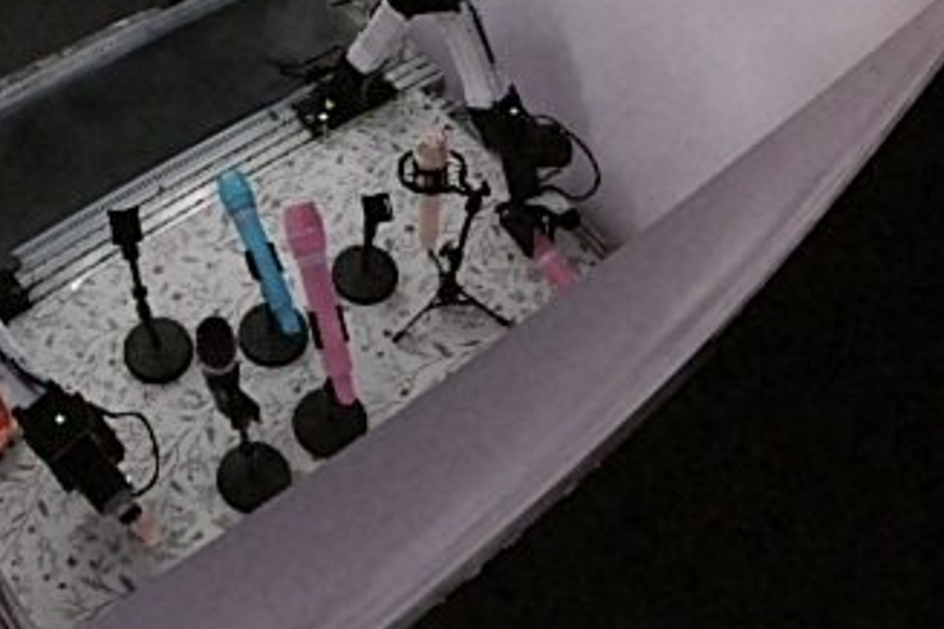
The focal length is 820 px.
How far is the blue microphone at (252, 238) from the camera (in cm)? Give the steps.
True size ≈ 23.2 cm
Edge pixels: (227, 170), (287, 331)
Size in pixels = √((287 - 227)² + (331 - 170)²) = 172 px
Distance = focal length · true size / size in pixels = 820 · 23.2 / 172 = 110.6 cm
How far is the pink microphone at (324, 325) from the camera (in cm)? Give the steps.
True size ≈ 23.4 cm
Edge pixels: (299, 202), (341, 403)
Size in pixels = √((341 - 299)² + (403 - 202)²) = 205 px
Distance = focal length · true size / size in pixels = 820 · 23.4 / 205 = 93.6 cm
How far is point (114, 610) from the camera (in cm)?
19.0
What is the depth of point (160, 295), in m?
1.265
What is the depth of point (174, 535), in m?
1.061
